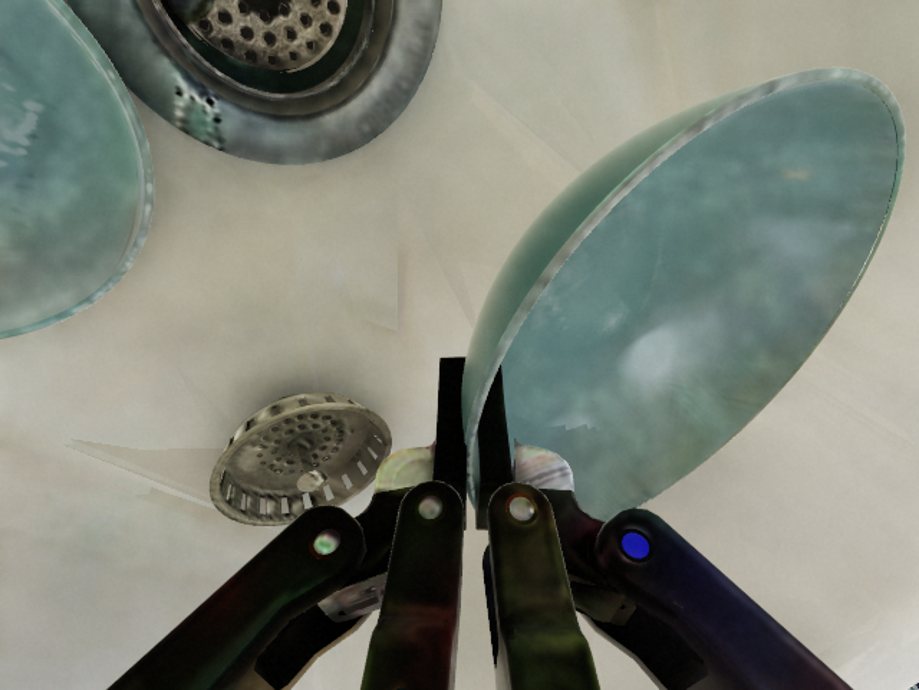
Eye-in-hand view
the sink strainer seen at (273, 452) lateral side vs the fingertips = Left
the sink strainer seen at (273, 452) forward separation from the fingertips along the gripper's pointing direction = 4.7 cm
